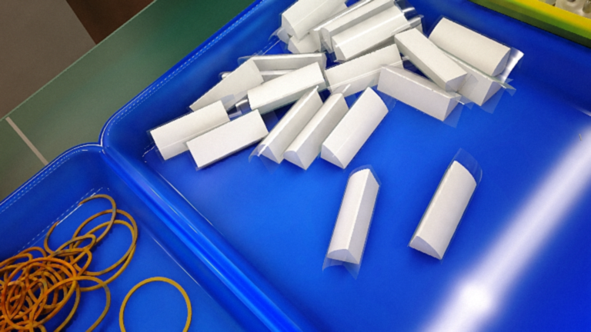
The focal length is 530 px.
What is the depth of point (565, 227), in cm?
29.3
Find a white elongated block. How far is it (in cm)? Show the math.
Pixel: (287, 94)
Edge pixels: (236, 108), (325, 73)
Apparent span = √((325 − 236)² + (108 − 73)²) = 96 px
Actual span ≈ 6.5 cm
Distance from the camera = focal length × actual span / apparent span = 530 × 6.5 / 96 = 35.9 cm
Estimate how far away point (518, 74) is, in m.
0.354
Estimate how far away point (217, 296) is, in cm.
30.4
